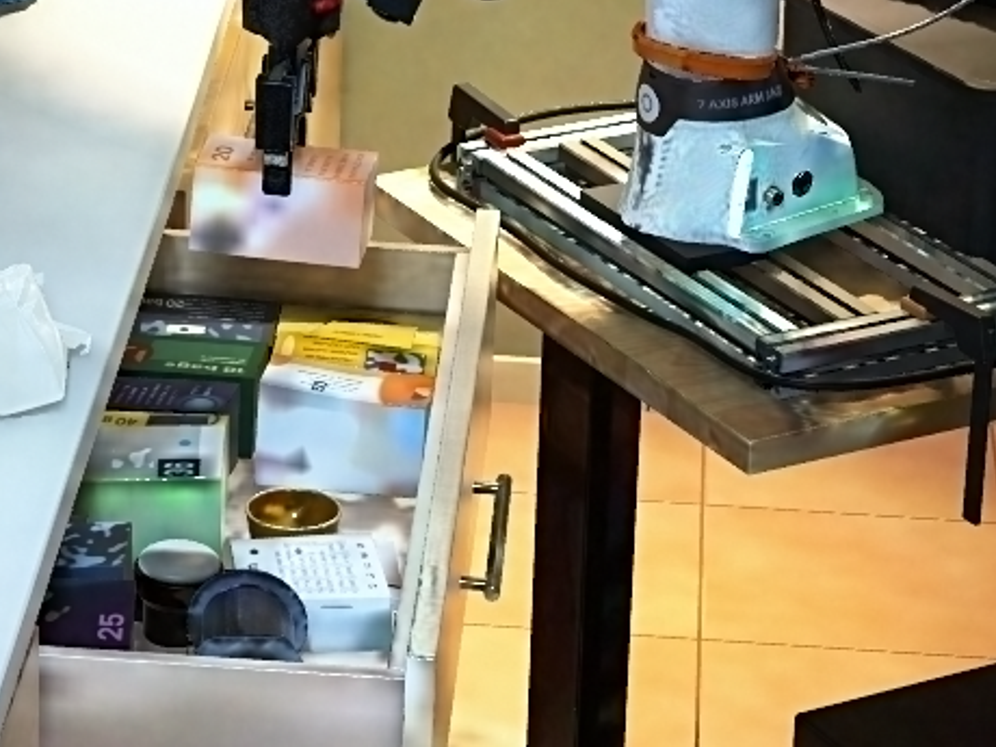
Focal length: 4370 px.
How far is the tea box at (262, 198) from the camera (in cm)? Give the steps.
Actual size ≈ 13.8 cm
Opposite edges: (192, 190), (374, 211)
Apparent size = √((374 - 192)² + (211 - 190)²) = 183 px
Distance = focal length × actual size / apparent size = 4370 × 13.8 / 183 = 329.5 cm
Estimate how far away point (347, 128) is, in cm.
526.3
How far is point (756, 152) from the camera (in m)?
3.624
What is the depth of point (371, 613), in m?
3.125
